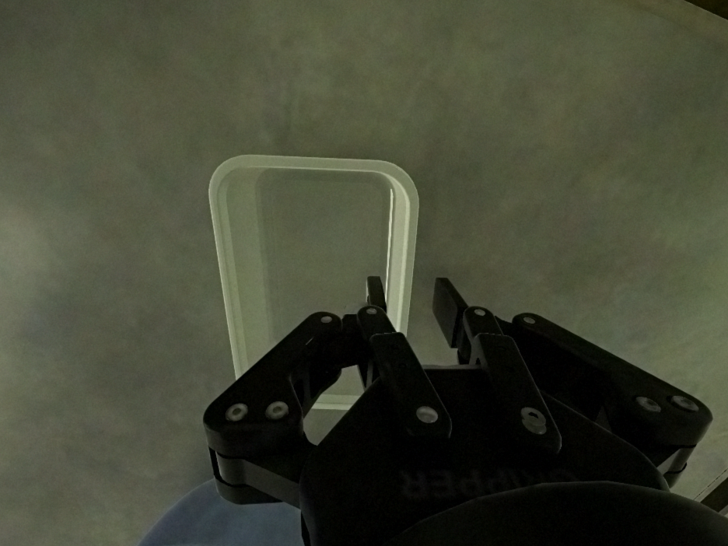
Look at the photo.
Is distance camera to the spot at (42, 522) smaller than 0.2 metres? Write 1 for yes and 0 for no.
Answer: 0
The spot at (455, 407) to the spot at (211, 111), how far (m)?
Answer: approximately 0.196 metres
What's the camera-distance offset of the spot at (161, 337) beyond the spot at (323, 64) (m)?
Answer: approximately 0.074 metres
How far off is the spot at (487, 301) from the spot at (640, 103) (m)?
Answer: approximately 0.147 metres
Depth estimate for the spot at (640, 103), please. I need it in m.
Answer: approximately 0.168 metres
